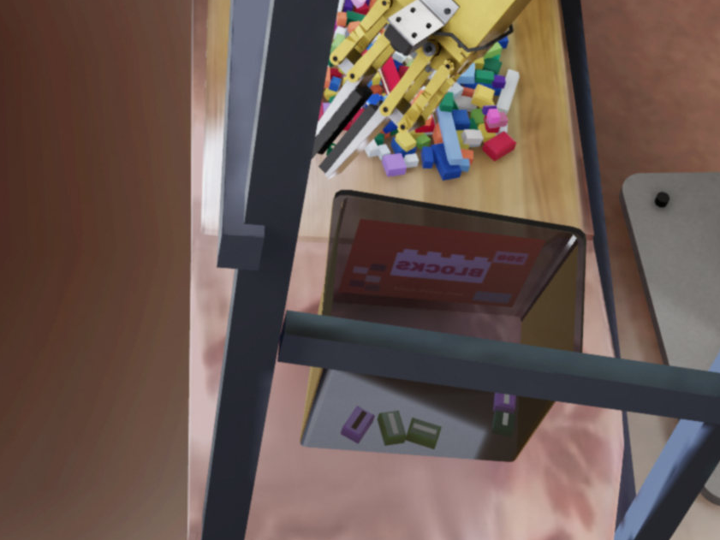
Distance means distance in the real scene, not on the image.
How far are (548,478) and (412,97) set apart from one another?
1.043ft

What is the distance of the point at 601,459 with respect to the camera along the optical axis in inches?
57.41

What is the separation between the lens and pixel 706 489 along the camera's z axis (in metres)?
1.974

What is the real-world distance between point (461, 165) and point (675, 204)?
2.209 ft

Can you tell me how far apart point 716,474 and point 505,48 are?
57.3 cm

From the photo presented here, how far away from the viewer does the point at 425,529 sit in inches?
55.02

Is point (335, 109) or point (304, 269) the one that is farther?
point (304, 269)

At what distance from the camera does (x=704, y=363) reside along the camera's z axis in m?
2.070

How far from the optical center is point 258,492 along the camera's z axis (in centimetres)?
139.4

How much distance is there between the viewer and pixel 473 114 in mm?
1628

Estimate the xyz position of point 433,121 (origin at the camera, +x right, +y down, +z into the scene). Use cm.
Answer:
(6.4, -12.9, 160.2)

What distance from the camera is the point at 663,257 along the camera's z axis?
215.0 centimetres

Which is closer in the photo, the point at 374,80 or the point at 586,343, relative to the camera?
the point at 586,343

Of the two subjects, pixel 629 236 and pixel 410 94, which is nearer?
pixel 410 94

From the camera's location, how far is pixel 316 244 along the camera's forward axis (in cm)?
153.8

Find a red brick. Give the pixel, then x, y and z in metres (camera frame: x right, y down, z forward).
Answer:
(500,150), at (0.122, -0.104, 1.604)

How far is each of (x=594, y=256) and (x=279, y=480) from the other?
14.07 inches

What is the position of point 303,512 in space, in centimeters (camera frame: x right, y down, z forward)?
(-4.2, 18.2, 139.0)
